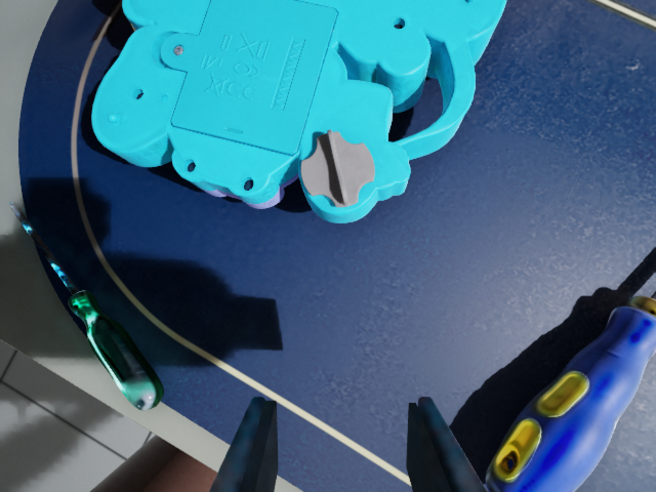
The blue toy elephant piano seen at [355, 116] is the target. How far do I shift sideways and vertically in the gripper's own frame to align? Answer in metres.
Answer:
Right 0.006 m, up 0.094 m
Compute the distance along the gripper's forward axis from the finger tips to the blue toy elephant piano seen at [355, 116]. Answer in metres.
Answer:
About 0.048 m
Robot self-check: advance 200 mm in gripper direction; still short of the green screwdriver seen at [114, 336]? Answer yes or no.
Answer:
No
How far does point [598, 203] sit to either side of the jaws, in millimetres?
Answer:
Right 120 mm
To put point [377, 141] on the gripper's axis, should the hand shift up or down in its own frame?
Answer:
Up
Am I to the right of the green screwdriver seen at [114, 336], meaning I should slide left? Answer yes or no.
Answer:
Yes
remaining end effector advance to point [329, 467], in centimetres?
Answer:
About 5.9 cm
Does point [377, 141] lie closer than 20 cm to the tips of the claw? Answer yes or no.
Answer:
Yes
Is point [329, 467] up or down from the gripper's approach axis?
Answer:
Down
